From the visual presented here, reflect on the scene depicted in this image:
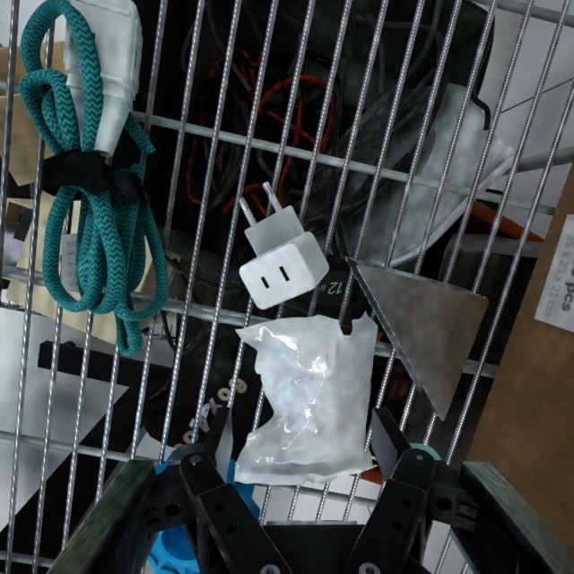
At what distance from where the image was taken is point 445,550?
0.872ft

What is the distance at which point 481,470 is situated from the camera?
126 mm

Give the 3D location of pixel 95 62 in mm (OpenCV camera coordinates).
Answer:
(-84, -99, 155)

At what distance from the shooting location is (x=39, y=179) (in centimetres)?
21.3

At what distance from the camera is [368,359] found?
0.729ft

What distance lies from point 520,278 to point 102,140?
0.310 m

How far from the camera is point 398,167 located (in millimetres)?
286

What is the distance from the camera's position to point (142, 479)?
0.123 m

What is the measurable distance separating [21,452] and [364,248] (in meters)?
1.210

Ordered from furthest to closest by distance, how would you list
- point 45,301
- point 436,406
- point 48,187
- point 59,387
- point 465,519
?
point 59,387, point 45,301, point 436,406, point 48,187, point 465,519

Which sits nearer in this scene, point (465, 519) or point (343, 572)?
point (343, 572)

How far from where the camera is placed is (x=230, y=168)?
33.4 centimetres

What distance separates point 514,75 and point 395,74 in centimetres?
63.0

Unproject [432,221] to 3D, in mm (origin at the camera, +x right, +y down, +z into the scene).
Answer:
(91, -40, 219)

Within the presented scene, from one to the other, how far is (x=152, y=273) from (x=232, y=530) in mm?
395

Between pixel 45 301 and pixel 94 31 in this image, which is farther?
pixel 45 301

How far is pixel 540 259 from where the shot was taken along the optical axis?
0.219 metres
